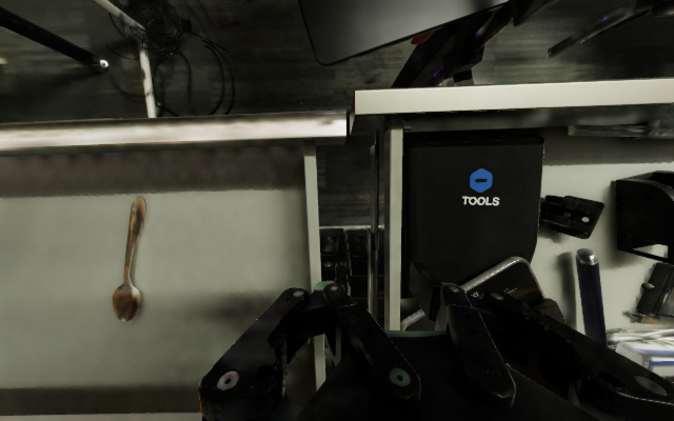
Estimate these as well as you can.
<question>Which sits in front relative to the camera, the spoon at x=122, y=303 or the point at x=443, y=362?</question>
<answer>The point at x=443, y=362, by the look of it.</answer>
<question>Which sits in front relative to the camera, the point at x=468, y=239 or the point at x=82, y=256?</question>
<answer>The point at x=468, y=239, by the look of it.</answer>
<question>Which sits in front relative to the camera, the point at x=210, y=77 or the point at x=613, y=115?</question>
<answer>The point at x=613, y=115, by the look of it.</answer>
<question>Which sits in front relative to the camera, the point at x=151, y=181 or the point at x=369, y=116?</question>
<answer>The point at x=369, y=116, by the look of it.</answer>
<question>Quick check: how far is the point at x=82, y=256 from the spoon at x=122, y=303? Roughly is fine.</question>
<answer>Approximately 3 inches.</answer>
<question>Estimate the real-world distance between the point at x=613, y=115 and the point at x=151, y=181. Roughly is fine.</question>
<answer>Somewhere around 18 inches.</answer>
